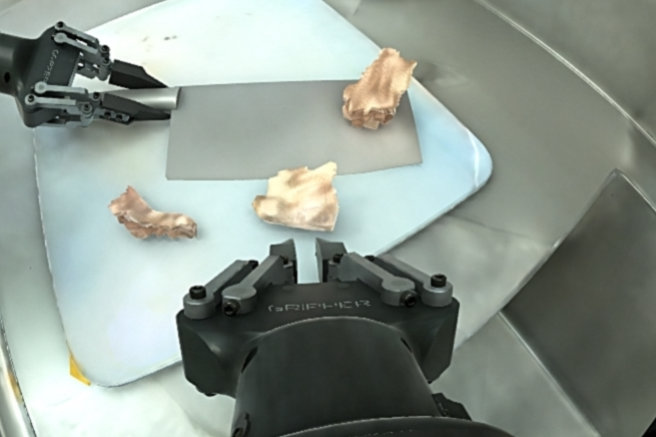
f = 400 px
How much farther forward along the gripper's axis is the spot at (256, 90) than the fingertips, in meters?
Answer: 0.106 m or so.
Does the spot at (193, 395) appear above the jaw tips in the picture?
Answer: No.
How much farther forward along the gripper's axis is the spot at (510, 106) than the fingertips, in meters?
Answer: 0.128 m or so.
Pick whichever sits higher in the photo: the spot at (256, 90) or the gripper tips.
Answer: The spot at (256, 90) is higher in the photo.
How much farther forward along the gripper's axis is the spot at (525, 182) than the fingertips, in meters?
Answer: 0.065 m or so.
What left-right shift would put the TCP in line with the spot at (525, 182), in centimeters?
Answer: Roughly 19.7 cm to the right for the spot at (525, 182).
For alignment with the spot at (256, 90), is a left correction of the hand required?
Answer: Yes.
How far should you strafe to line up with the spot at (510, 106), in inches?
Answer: 8.6 in to the right to line up with the spot at (510, 106).
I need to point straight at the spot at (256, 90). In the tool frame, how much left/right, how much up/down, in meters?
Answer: Aligning the claw with the spot at (256, 90) in the end effector's frame takes 0.034 m to the left and 0.096 m up.
